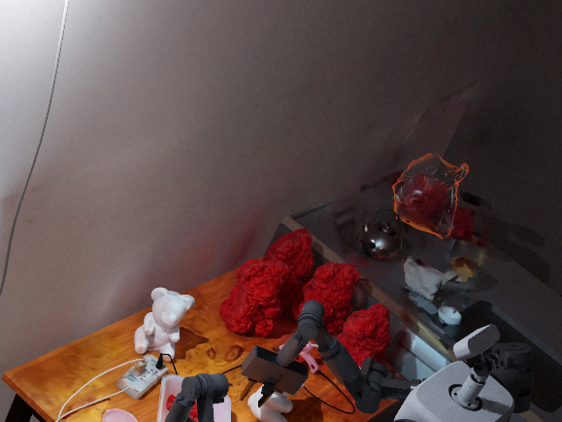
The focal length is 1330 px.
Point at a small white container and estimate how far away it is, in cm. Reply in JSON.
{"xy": [444, 313], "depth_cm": 440.9}
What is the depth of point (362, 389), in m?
3.629
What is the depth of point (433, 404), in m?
3.146
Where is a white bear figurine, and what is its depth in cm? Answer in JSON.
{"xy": [169, 312], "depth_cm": 378.6}
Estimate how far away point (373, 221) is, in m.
4.583
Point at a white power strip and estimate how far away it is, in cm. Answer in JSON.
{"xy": [125, 379], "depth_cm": 369.5}
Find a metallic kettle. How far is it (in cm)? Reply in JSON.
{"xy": [374, 241], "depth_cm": 451.6}
